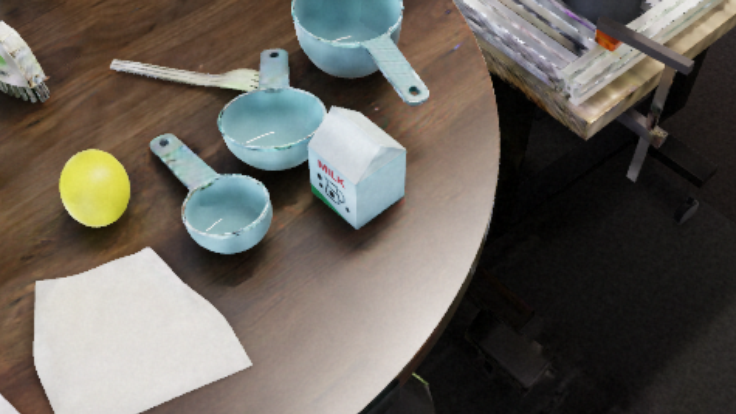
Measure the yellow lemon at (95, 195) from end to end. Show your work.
True size ≈ 5.6 cm
Opposite edges: (95, 150), (95, 225)
Size in the image = 225 - 150 = 75 px
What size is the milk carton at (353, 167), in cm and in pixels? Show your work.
True size ≈ 8.3 cm
Opposite edges: (313, 135), (396, 201)
Size in the image = sqrt((396 - 313)^2 + (201 - 135)^2) = 106 px
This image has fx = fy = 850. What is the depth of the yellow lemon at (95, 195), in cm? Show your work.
Depth = focal length * true size / size in the image = 850 * 5.6 / 75 = 63.5 cm
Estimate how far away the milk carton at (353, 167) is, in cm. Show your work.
Depth = focal length * true size / size in the image = 850 * 8.3 / 106 = 66.6 cm
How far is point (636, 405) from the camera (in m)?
1.789
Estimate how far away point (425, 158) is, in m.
0.691
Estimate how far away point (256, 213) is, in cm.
63.5
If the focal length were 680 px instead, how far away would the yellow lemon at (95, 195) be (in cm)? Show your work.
Depth = focal length * true size / size in the image = 680 * 5.6 / 75 = 50.8 cm
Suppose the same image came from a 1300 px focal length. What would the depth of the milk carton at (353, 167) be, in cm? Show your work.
Depth = focal length * true size / size in the image = 1300 * 8.3 / 106 = 101.8 cm
